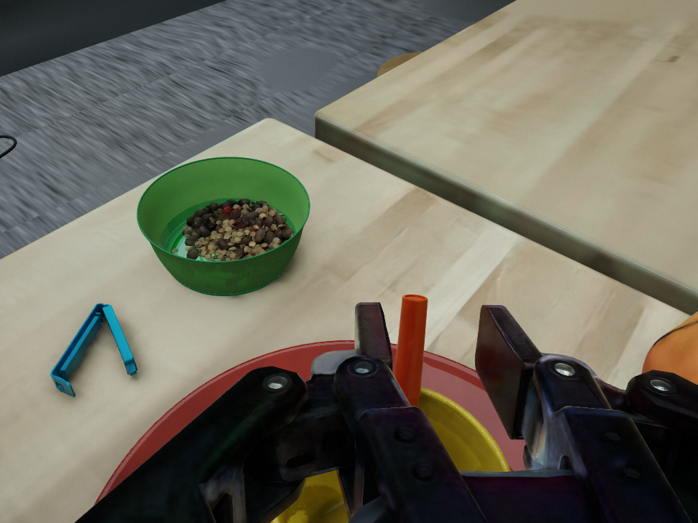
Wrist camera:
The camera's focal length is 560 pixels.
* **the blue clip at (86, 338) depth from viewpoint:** 0.35 m
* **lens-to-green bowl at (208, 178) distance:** 0.44 m
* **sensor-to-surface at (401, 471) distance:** 0.08 m
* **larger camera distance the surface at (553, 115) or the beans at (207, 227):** The surface at (553, 115)
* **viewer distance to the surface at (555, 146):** 0.57 m
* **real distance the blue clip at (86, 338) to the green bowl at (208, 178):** 0.15 m
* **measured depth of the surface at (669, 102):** 0.65 m
